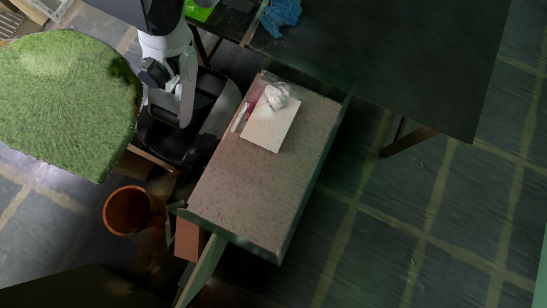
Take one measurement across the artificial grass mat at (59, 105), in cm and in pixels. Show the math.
True span ~ 69.6 cm
Edge pixels: (37, 159), (89, 35)
Span in the image = sqrt((89 - 37)**2 + (159 - 35)**2) = 134 px
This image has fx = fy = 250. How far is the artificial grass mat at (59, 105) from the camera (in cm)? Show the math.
Distance = focal length * true span / span in the image = 250 * 69.6 / 134 = 129.9 cm
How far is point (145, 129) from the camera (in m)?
1.636
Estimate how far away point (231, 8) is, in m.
1.354
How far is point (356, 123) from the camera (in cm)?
209.2
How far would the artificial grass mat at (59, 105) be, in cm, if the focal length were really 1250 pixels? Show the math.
Distance = focal length * true span / span in the image = 1250 * 69.6 / 134 = 649.3 cm
